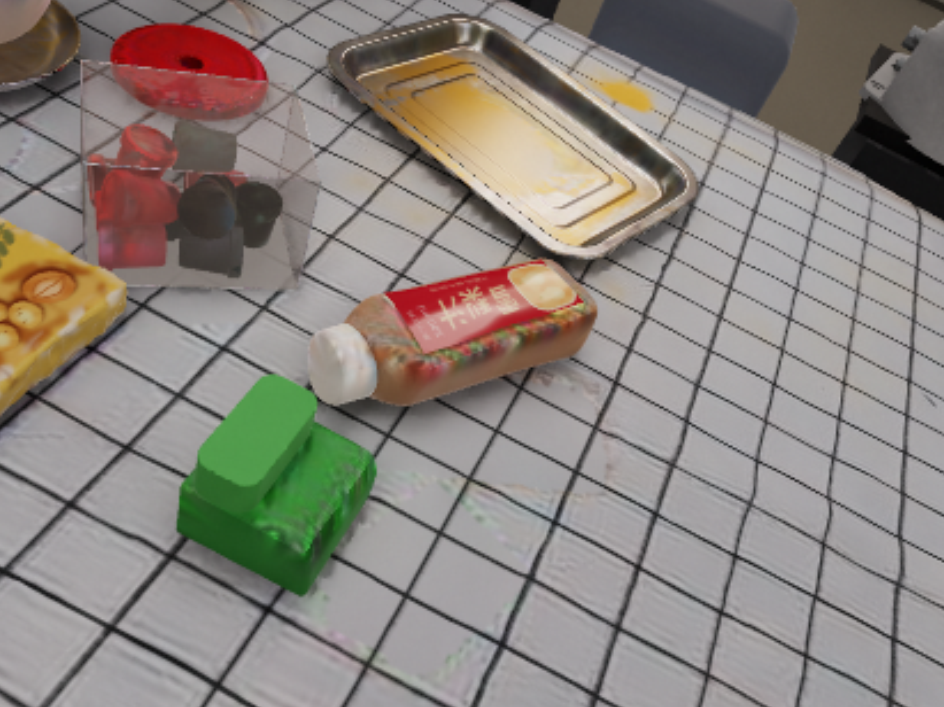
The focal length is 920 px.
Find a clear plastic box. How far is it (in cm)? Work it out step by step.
Pixel: (164, 152)
Endpoints: (80, 172), (321, 179)
Size in the image = √((321 − 80)² + (179 − 172)²) = 241 px
Actual size ≈ 11.0 cm
Distance from the camera = focal length × actual size ÷ size in the image = 920 × 11.0 ÷ 241 = 42.0 cm
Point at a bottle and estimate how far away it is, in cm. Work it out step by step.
Pixel: (497, 331)
Endpoints: (459, 275), (490, 378)
Size in the image = √((490 − 459)² + (378 − 275)²) = 108 px
Actual size ≈ 5.9 cm
Distance from the camera = focal length × actual size ÷ size in the image = 920 × 5.9 ÷ 108 = 50.3 cm
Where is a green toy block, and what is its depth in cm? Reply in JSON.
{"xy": [251, 478], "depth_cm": 36.0}
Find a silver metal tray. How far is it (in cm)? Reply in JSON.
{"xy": [554, 191], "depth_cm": 65.6}
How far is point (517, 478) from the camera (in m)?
0.48
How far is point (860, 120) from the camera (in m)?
0.90
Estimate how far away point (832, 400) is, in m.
0.60
